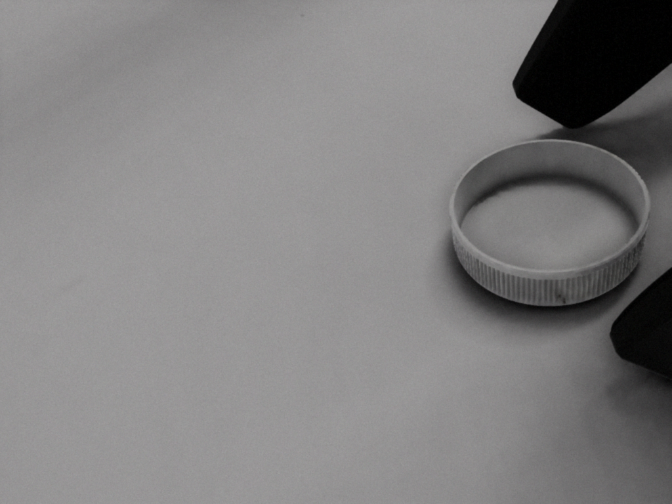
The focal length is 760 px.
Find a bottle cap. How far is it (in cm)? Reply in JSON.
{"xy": [568, 205], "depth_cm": 16.7}
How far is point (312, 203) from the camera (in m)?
0.187
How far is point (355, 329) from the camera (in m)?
0.158
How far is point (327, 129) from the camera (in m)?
0.206
